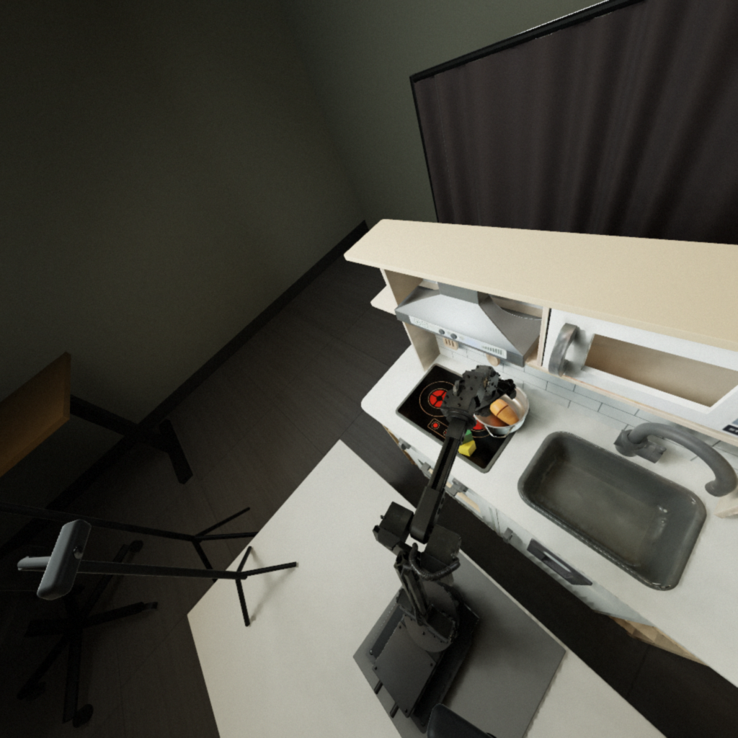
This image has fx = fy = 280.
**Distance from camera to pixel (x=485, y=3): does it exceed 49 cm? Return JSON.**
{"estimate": true}

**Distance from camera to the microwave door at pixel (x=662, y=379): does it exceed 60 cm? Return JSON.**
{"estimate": false}

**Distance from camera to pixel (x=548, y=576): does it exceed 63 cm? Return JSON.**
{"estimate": true}

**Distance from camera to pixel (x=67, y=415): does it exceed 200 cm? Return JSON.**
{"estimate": false}

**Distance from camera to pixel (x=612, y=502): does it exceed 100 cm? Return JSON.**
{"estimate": false}

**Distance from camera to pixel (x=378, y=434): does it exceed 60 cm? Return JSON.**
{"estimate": true}

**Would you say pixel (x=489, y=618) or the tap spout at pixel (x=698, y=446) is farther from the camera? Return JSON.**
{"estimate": "pixel (x=489, y=618)"}

